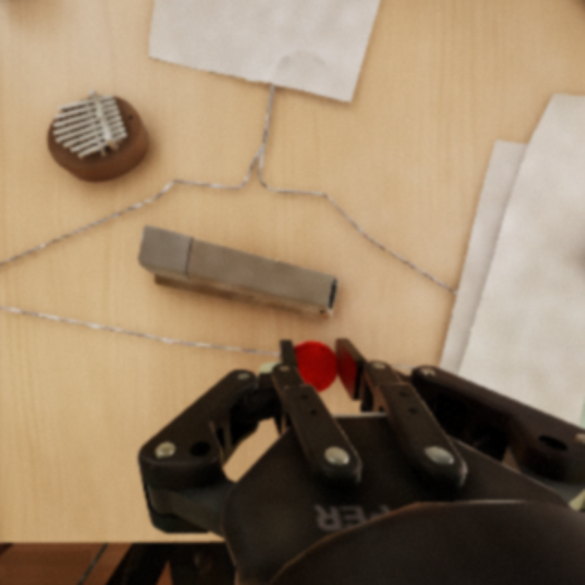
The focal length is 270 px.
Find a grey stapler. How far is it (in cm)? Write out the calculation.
Position in the image: (245, 275)
Opposite edges: (140, 251), (334, 300)
Apparent span = √((334 - 140)² + (300 - 251)²) = 200 px
Real span ≈ 12.2 cm
Depth = focal length · real span / apparent span = 270 · 12.2 / 200 = 16.5 cm
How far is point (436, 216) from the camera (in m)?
0.203
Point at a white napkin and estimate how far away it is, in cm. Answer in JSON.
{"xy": [249, 22], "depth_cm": 20.7}
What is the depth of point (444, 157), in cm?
20.3
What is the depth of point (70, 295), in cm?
21.8
